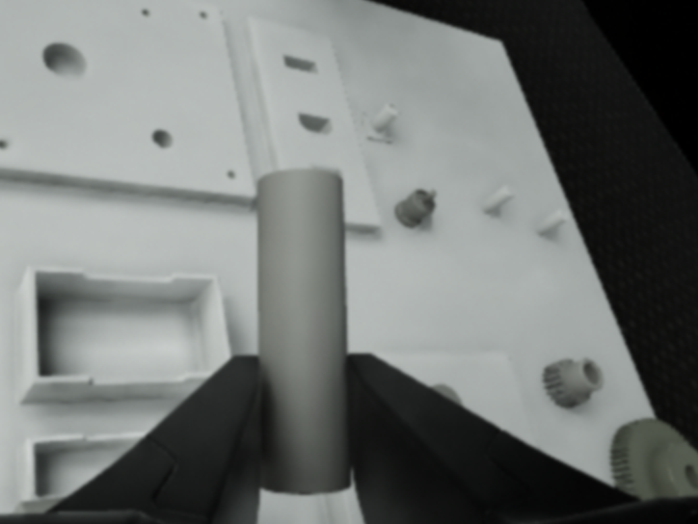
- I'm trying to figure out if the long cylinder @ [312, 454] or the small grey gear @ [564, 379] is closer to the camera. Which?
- the long cylinder
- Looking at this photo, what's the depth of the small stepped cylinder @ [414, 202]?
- 12.9 inches
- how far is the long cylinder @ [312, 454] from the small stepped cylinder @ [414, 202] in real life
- 9.4 inches
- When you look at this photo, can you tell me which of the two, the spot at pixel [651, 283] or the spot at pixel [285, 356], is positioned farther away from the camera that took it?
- the spot at pixel [651, 283]
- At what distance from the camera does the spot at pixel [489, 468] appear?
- 2.7 inches
